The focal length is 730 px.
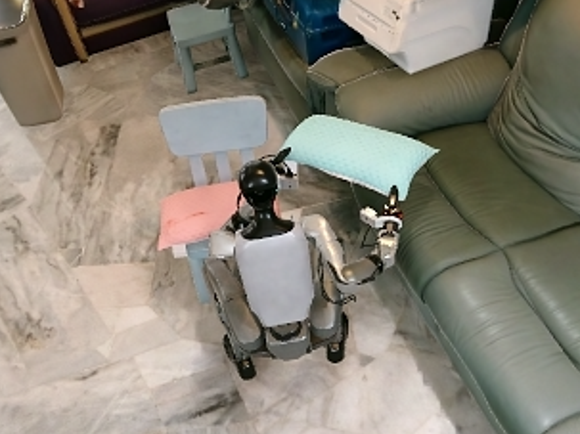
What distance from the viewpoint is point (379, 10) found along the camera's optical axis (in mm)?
2447

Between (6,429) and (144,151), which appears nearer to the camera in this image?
(6,429)

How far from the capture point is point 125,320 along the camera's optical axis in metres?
2.74

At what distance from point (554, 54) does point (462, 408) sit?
3.725ft

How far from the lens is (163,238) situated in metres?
2.56

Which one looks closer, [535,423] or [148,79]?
[535,423]

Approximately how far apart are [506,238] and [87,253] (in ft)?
5.50

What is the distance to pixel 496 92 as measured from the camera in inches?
101.24

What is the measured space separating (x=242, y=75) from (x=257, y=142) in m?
1.17

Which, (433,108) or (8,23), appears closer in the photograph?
(433,108)

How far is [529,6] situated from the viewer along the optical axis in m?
2.48

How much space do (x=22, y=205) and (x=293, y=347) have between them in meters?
1.65

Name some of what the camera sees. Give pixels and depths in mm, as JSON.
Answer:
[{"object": "blue chair", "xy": [219, 119], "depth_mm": 2546}, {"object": "tall grey bin", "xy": [20, 73], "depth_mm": 3393}]

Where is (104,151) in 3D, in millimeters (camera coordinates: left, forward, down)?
(872, 3430, -305)

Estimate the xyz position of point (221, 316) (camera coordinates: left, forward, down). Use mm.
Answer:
(232, 2457, 335)

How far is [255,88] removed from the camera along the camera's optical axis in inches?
142.36

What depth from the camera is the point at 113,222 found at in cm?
310.0

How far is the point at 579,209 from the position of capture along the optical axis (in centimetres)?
229.1
